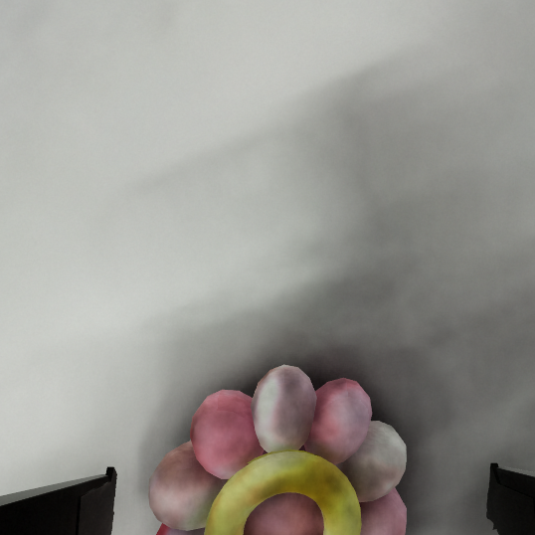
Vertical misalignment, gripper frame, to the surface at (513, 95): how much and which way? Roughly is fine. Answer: Up 11 centimeters.
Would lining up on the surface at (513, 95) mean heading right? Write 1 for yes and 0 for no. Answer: 1
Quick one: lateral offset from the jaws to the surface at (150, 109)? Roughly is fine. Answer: Left 5 centimeters.
